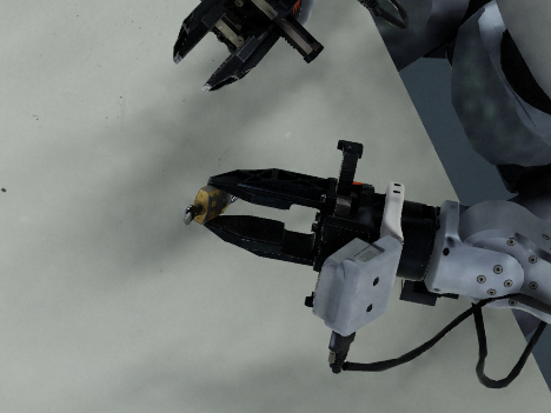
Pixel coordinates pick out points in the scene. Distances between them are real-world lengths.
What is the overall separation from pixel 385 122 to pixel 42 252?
272 millimetres

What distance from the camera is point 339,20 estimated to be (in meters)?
1.519

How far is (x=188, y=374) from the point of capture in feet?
4.524

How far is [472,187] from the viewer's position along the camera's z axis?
2371 millimetres

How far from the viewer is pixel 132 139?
1442mm

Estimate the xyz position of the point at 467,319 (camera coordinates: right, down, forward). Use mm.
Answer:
(133, 78, 1440)

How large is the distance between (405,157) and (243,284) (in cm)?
16.1

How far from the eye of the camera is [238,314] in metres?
1.405

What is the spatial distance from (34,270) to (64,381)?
0.266ft

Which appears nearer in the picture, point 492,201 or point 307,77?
point 492,201

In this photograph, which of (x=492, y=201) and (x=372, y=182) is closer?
(x=492, y=201)

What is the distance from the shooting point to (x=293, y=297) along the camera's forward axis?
4.655 ft

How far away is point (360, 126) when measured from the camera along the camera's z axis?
1486 millimetres

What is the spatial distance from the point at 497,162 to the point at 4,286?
444mm

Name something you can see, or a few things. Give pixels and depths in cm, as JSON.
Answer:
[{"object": "brass padlock", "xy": [206, 208], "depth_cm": 129.0}]

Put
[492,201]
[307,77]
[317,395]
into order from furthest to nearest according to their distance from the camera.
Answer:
1. [307,77]
2. [317,395]
3. [492,201]

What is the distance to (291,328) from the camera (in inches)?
55.46

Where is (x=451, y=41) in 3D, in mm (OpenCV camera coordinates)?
(142, -133, 1670)
